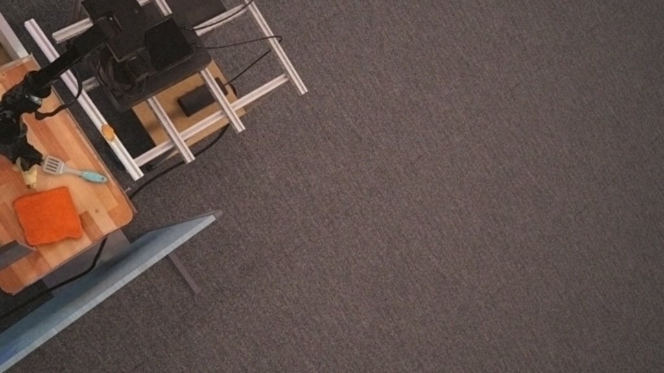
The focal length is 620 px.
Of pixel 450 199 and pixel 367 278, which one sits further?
pixel 450 199

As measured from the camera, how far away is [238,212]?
197.7cm

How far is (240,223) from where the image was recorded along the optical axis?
197.5 centimetres

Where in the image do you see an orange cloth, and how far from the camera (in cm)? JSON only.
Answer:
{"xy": [53, 204], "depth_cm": 125.8}

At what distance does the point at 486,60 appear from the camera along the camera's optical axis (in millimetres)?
2520

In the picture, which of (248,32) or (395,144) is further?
(395,144)

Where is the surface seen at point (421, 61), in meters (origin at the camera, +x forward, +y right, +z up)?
(2.376, 0.339, 0.478)

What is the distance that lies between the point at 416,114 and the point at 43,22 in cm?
128.3

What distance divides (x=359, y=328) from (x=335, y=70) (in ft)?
2.947

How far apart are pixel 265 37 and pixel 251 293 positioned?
0.841 meters

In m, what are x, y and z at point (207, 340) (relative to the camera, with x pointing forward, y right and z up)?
(1.878, -0.376, -0.465)

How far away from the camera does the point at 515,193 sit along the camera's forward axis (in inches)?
98.04

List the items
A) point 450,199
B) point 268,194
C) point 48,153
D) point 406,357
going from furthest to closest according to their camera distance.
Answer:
point 450,199 → point 406,357 → point 268,194 → point 48,153

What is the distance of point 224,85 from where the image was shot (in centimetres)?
181.4

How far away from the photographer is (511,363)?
2365 mm

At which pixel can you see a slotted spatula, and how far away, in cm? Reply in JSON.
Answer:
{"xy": [87, 175], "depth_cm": 129.2}

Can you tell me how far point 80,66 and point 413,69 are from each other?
117.2 centimetres

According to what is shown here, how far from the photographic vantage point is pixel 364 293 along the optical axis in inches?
84.00

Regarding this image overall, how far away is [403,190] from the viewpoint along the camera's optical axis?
2259 mm
